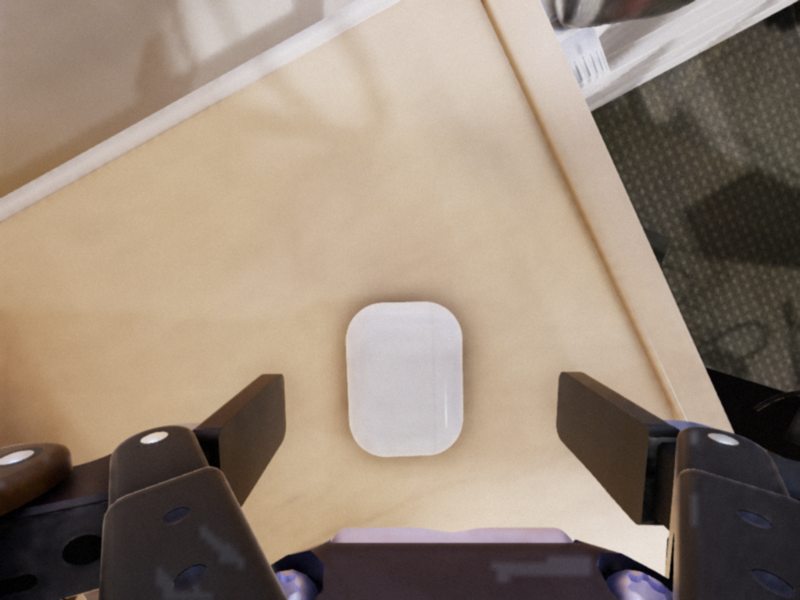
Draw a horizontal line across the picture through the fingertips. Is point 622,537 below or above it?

below

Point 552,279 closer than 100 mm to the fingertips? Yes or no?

yes

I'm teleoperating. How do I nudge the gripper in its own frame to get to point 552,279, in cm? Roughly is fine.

6 right / 4 up / 2 forward

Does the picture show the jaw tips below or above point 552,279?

below

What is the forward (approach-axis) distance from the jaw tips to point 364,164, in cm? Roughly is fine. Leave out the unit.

2

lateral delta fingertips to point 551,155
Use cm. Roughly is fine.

6 right

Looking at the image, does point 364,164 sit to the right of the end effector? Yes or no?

no

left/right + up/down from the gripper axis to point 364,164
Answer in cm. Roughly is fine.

2 left / 8 up

